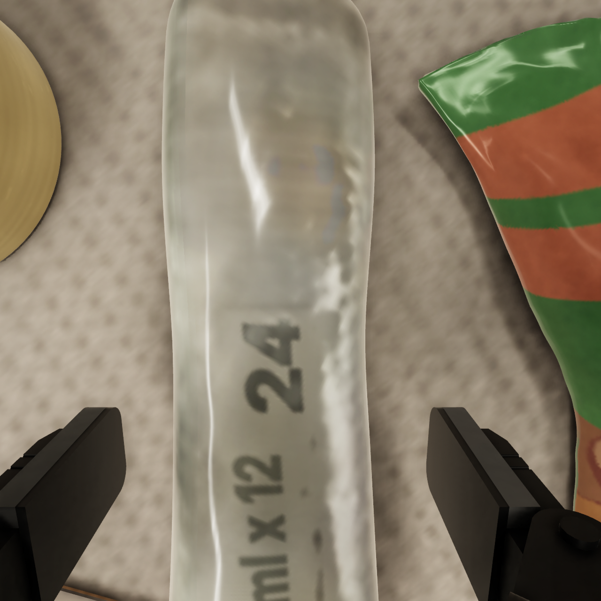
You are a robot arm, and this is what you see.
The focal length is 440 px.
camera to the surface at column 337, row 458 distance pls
9.2cm
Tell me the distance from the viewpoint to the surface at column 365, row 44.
9.8cm
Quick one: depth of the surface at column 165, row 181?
9.3cm
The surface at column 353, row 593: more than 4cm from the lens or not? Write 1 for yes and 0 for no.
1
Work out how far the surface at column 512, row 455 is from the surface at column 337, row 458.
3.6cm
